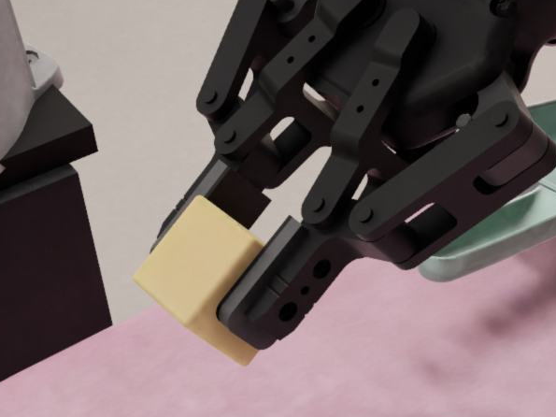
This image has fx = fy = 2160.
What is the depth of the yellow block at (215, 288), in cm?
63.9
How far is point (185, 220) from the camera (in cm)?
64.8
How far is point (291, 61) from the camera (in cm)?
65.2
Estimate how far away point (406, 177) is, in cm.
61.1
